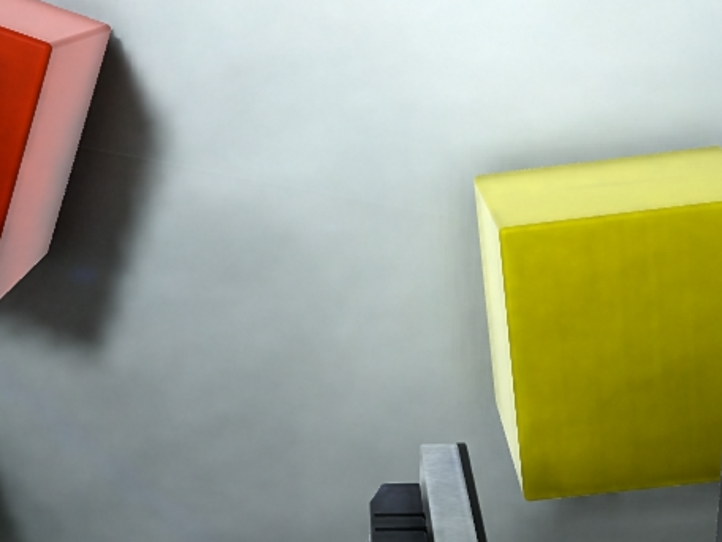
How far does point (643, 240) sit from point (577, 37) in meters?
0.057

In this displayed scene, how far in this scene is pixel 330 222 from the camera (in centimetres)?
25.2

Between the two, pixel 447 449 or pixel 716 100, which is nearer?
pixel 447 449

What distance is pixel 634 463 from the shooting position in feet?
0.695

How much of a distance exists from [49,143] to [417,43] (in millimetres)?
74

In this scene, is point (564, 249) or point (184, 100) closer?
point (564, 249)

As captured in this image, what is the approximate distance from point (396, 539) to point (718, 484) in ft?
0.469

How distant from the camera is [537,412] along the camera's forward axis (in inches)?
8.24

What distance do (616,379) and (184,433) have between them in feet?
0.327

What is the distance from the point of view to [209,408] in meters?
0.262

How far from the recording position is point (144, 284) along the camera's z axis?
0.836 ft

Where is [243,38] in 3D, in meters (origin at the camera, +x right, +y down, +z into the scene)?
(-0.023, -0.046, 0.242)

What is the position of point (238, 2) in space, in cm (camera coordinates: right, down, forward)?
(-2.4, -5.2, 24.0)

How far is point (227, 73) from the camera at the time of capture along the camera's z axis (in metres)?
0.244

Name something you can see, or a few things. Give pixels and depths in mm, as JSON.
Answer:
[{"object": "yellow block", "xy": [635, 344], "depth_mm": 206}]

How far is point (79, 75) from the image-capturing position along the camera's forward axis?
22.4 cm

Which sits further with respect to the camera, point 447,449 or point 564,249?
point 564,249

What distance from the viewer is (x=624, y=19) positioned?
241 mm
